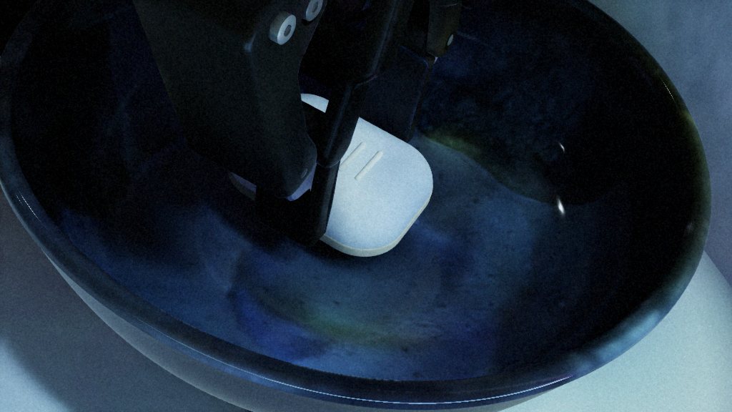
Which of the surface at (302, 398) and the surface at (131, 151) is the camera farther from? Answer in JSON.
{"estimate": "surface at (131, 151)"}

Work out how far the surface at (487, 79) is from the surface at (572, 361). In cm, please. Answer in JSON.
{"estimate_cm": 14.6}

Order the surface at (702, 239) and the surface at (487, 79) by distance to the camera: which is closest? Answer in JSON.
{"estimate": "surface at (702, 239)"}

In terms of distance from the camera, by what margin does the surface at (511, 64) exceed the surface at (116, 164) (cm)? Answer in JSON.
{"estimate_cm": 4.2}

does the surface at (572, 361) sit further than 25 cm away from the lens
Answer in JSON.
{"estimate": false}

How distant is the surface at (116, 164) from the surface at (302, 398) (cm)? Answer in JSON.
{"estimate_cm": 11.7}

